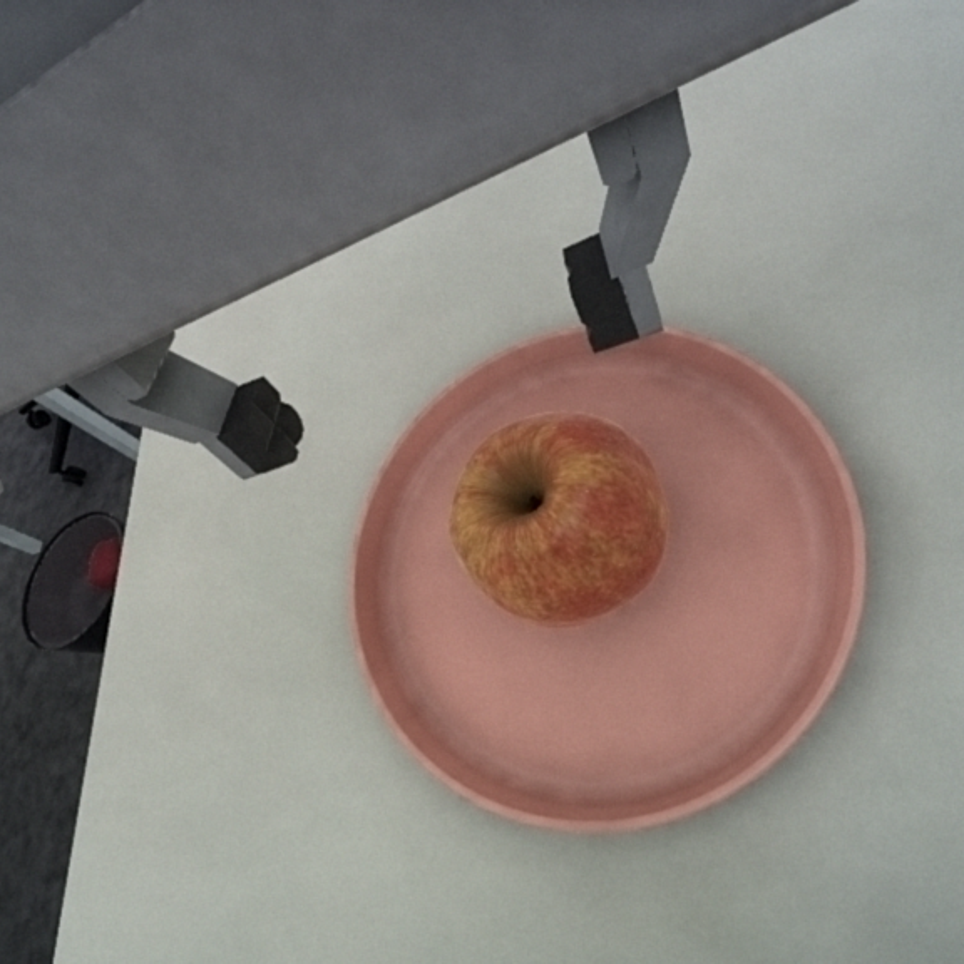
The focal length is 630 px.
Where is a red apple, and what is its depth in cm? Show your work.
Location: (548, 491)
Edge pixels: (455, 554), (661, 485)
Span in the image = √((661 − 455)² + (554 − 485)²) = 217 px
Actual span ≈ 7.1 cm
Distance = focal length × actual span ÷ span in the image = 630 × 7.1 ÷ 217 = 20.6 cm
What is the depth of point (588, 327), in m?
0.128
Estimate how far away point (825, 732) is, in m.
0.203
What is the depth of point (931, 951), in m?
0.174
